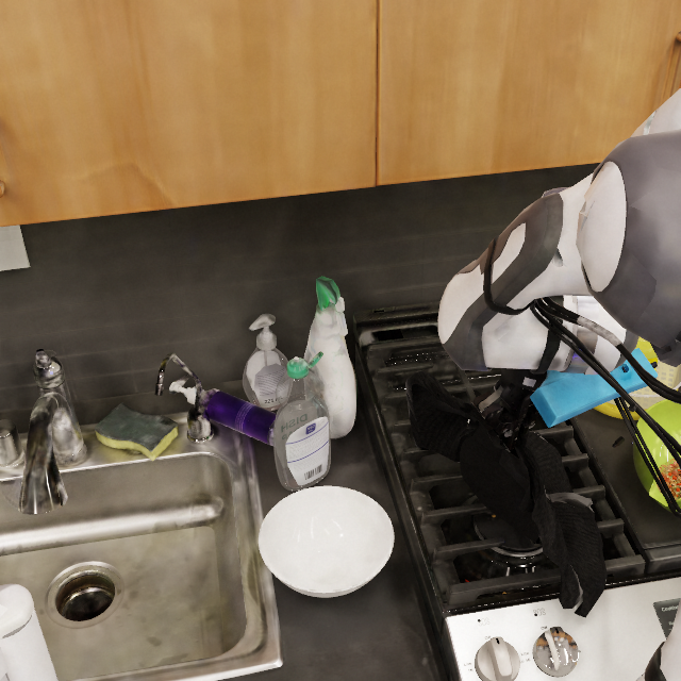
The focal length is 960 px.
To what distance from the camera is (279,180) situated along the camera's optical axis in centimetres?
106.3

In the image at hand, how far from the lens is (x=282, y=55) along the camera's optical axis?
3.206 feet

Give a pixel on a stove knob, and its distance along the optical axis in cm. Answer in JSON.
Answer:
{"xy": [548, 646], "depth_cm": 110.1}

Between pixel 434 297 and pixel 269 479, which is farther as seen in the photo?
pixel 434 297

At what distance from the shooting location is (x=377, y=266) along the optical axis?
152.2 cm

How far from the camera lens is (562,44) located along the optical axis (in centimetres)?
102.6

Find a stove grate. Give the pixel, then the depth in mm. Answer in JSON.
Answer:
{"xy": [413, 474], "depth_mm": 1314}

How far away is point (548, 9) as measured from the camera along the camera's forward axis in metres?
1.000

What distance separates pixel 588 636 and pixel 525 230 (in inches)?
24.21

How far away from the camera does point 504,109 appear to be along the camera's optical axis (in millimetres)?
1061

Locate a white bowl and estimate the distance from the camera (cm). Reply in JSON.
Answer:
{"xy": [344, 536], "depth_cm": 130.7}

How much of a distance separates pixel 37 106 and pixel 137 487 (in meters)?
0.707

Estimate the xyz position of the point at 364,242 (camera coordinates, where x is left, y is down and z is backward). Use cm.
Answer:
(-3.7, -15.2, -148.9)

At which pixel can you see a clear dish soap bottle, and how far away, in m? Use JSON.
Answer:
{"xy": [312, 454], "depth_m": 1.375}

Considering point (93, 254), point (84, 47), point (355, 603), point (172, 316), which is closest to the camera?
point (84, 47)

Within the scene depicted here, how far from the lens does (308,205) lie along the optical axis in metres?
1.431

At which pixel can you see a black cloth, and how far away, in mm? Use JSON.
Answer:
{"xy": [512, 490], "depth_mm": 1154}

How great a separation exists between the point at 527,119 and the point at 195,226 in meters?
0.550

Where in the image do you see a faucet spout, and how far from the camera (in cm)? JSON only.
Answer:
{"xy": [47, 493], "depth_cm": 117.4}

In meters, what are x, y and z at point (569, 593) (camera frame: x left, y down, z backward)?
(-0.261, 0.288, -1.094)

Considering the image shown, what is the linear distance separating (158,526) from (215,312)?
35.0cm

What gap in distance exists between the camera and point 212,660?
1.186 m

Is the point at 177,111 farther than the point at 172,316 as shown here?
No
